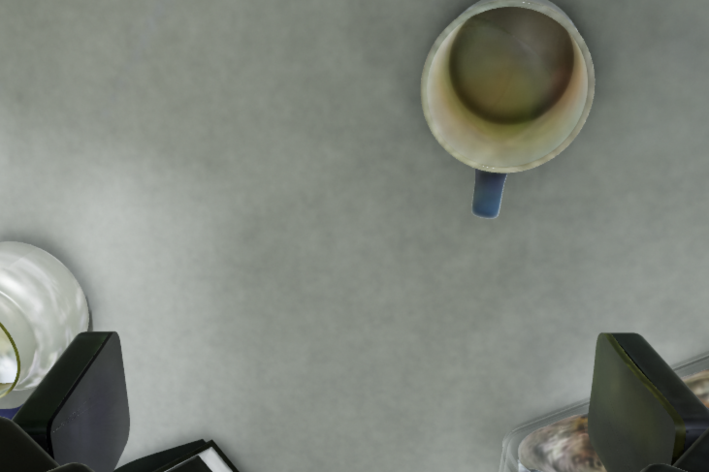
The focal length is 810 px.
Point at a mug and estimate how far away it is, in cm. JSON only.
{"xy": [493, 58], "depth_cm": 34.4}
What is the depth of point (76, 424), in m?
0.122
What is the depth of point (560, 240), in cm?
38.0
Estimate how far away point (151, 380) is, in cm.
46.9
